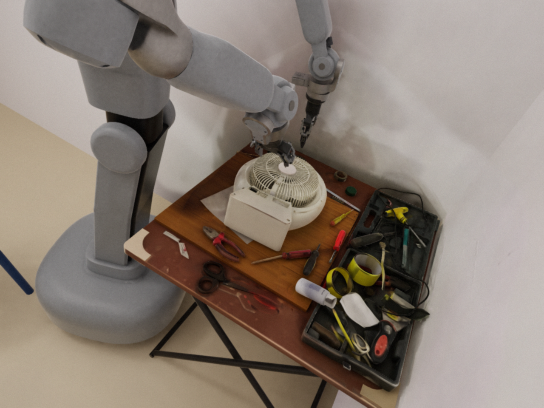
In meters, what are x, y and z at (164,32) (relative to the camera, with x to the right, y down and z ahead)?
(-0.117, -0.186, 0.383)

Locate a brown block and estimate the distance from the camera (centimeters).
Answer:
(324, 332), 84.1 centimeters

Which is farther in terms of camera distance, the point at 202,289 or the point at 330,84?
the point at 330,84

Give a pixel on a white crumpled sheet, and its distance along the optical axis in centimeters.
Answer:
(355, 304), 91.5 centimeters

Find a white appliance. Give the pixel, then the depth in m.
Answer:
(290, 206), 0.995 m

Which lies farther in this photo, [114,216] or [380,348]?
[114,216]

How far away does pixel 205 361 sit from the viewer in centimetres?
119.9

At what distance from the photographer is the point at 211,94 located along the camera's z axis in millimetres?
472

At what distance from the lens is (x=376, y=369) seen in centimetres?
82.4

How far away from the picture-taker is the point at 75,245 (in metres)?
1.42

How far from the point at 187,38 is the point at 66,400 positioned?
1.40 meters

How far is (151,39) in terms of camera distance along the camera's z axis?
1.260ft

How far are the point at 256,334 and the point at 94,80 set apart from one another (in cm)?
71.7

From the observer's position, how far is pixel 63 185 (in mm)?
1998

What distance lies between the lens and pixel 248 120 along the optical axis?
62.8 cm

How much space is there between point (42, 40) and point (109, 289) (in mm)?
1173

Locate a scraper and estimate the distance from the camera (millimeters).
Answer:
[390, 333], 864 millimeters

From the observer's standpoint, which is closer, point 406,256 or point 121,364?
point 406,256

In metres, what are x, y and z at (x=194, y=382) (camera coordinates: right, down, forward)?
(-0.307, 0.712, 1.404)

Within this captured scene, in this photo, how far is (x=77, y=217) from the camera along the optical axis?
186.1 centimetres

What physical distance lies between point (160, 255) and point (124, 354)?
747 millimetres

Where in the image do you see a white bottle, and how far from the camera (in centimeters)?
(307, 289), 89.0 centimeters

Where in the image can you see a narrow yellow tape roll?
(342, 270)
